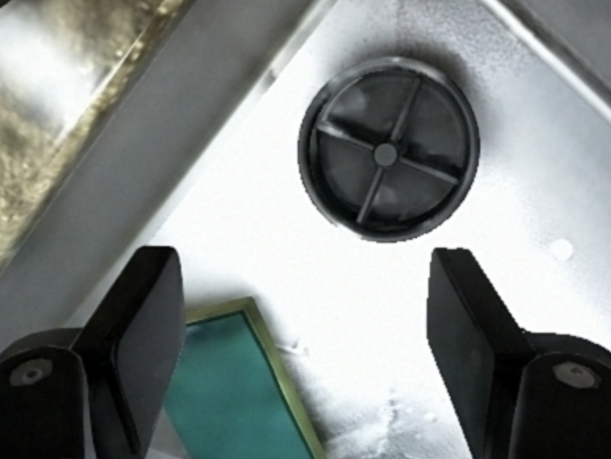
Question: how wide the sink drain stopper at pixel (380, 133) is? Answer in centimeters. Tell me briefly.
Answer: Maybe 8.6 cm.

